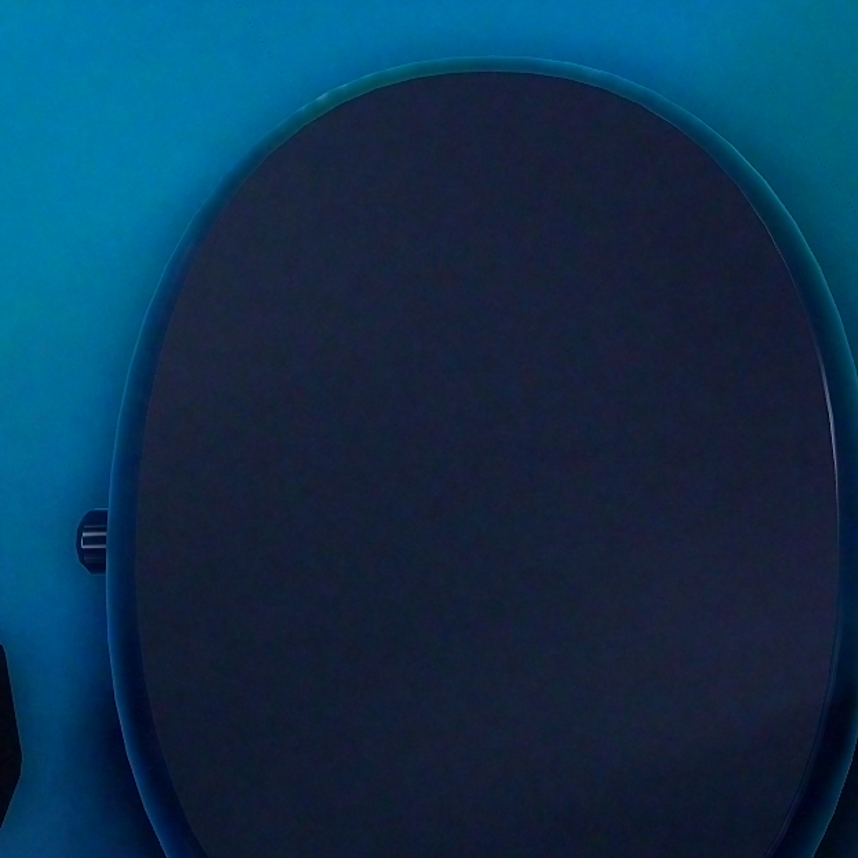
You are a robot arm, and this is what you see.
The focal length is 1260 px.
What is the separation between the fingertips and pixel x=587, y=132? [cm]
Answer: 5.4 cm
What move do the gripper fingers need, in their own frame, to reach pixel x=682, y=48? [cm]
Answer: 2.2 cm to the right, 6.0 cm up and 4.0 cm forward
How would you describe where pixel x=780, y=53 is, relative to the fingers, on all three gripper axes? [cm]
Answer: 3.3 cm to the right, 5.9 cm up and 4.0 cm forward
